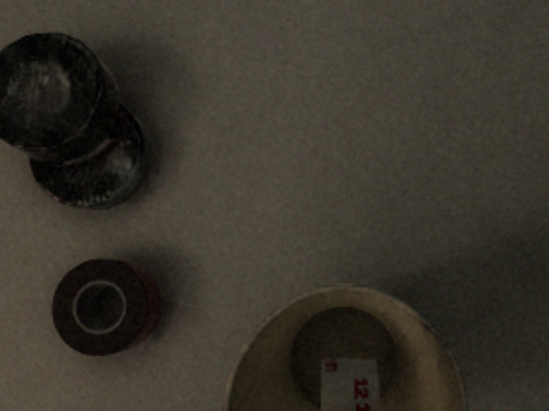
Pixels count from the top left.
Between the tape roll near (75,313) and pixel (445,83), the distance is 10 inches.
Between pixel (256,166) and pixel (532,154), the distance is 7 inches.
Between pixel (494,146) and pixel (71,290), the distance is 10 inches.
Between pixel (443,240) and pixel (431,61), the distance is 4 inches.
